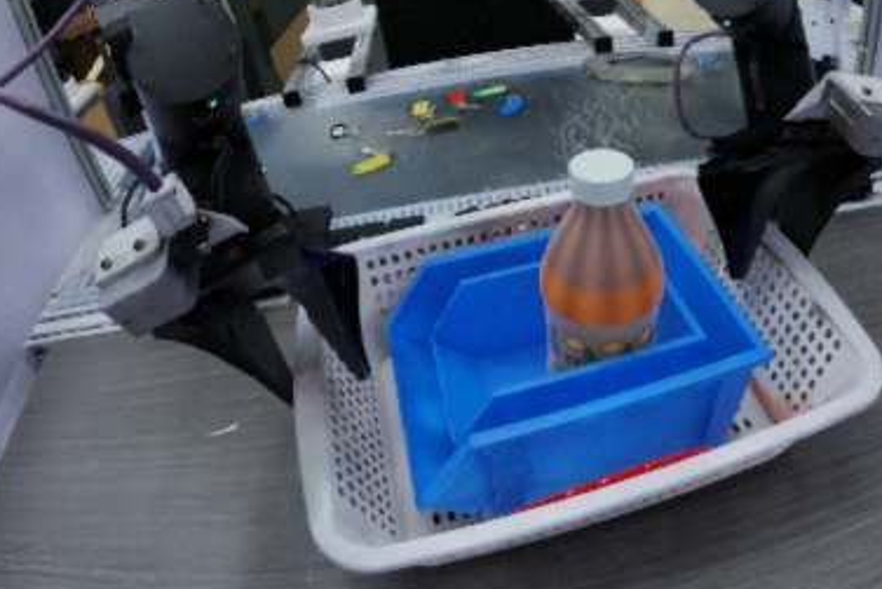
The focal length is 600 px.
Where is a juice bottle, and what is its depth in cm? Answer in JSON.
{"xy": [587, 266], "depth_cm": 33.6}
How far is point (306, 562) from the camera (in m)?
0.369
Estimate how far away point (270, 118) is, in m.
0.946
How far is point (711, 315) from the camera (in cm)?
38.3
